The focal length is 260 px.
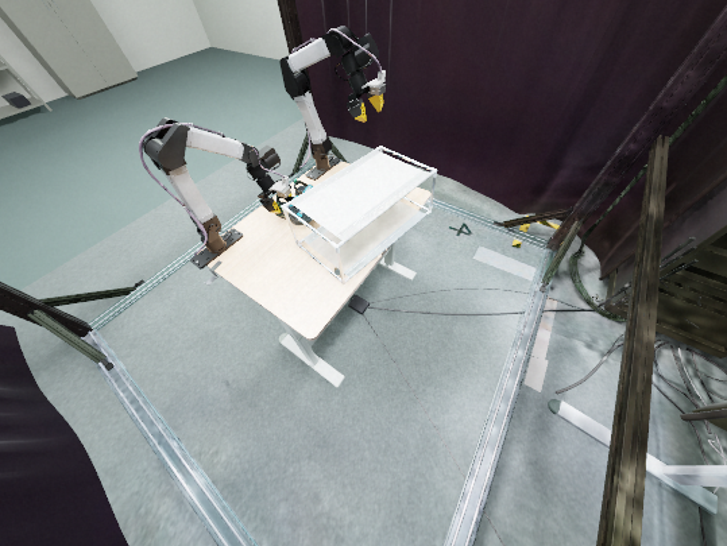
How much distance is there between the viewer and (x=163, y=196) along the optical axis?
225.2 cm

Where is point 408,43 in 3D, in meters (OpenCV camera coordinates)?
(0.312, -1.607, 1.735)

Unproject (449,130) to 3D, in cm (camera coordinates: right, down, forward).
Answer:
(66.0, -110.3, 194.1)

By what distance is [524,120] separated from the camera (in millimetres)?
1573

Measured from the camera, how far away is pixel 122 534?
3.480ft

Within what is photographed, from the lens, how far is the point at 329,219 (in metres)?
0.804

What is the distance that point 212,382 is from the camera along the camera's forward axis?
1360 mm

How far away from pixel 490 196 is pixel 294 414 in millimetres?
1937

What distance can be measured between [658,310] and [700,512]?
0.747 meters

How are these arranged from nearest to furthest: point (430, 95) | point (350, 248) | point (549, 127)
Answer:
1. point (350, 248)
2. point (549, 127)
3. point (430, 95)

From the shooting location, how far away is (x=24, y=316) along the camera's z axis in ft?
4.154

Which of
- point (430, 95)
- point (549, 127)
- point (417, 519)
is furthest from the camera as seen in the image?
point (430, 95)

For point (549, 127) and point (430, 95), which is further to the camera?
point (430, 95)

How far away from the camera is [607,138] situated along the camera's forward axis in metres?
1.381

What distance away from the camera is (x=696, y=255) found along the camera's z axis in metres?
1.013

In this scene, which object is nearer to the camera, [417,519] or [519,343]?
[417,519]

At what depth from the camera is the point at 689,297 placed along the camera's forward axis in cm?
113.4

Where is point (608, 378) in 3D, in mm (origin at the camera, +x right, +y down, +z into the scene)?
(1144, 478, 1267)

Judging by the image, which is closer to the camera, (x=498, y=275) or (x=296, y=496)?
(x=296, y=496)

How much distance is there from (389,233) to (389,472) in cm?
96.1

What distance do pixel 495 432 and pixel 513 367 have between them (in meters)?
0.304

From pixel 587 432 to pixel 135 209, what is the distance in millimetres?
3230

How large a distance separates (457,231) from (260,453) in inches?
65.47
